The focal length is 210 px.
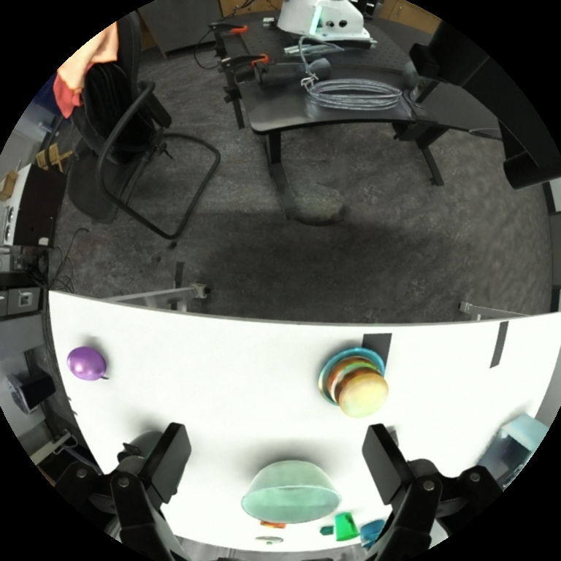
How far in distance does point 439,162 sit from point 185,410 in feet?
5.945

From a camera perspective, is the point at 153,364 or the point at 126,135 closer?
the point at 153,364

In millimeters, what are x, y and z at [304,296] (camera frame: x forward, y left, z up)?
(1056, -119, -79)

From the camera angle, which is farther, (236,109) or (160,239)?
(160,239)

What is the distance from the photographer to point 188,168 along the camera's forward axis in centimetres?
101.9

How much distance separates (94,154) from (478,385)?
146.4 cm

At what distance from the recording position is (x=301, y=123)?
293mm

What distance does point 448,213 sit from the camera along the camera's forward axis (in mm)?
1048

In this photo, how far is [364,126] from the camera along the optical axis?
101.9cm

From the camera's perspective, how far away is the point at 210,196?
1.029 meters

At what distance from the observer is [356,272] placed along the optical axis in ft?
3.460

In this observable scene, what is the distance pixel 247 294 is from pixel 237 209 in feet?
1.442

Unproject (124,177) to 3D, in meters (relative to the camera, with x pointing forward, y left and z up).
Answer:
(0.539, 0.547, 0.360)

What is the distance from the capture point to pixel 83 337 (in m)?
0.262

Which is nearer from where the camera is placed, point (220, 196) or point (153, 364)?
point (153, 364)

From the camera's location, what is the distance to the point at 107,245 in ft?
3.374

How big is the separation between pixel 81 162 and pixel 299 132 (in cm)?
116.1

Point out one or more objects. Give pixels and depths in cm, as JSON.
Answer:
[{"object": "black chair", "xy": [104, 193], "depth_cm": 44.4}, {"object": "green bowl", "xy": [304, 483], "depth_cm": 19.9}, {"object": "purple fruit", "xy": [94, 363], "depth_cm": 22.9}]
